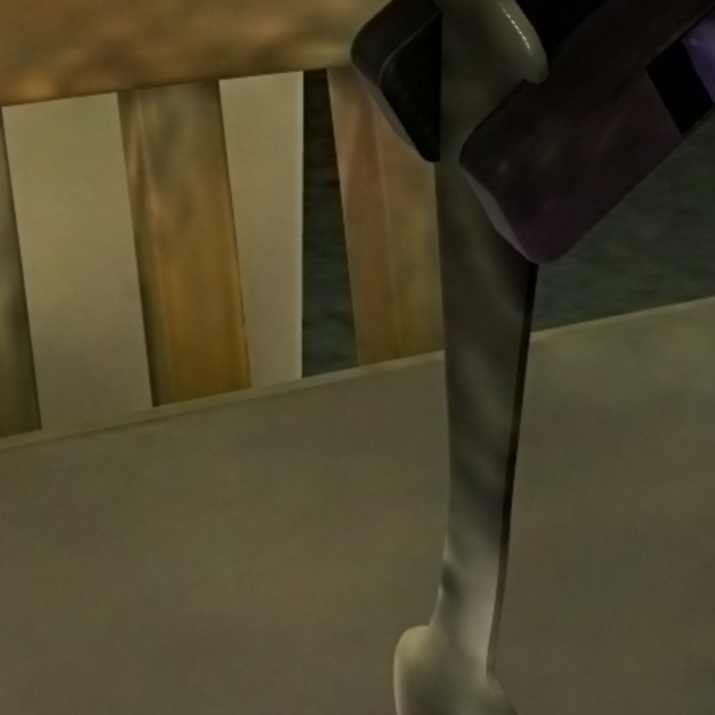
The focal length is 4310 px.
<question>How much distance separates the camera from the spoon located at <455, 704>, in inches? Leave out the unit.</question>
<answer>21.3</answer>
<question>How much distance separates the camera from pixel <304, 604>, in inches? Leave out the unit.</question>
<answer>38.5</answer>
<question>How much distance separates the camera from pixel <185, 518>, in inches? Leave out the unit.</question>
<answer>40.1</answer>
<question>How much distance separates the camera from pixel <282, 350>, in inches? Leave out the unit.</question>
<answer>81.9</answer>
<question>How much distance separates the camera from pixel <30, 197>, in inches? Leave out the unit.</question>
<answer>78.3</answer>
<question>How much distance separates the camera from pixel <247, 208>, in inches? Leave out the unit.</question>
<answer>80.4</answer>
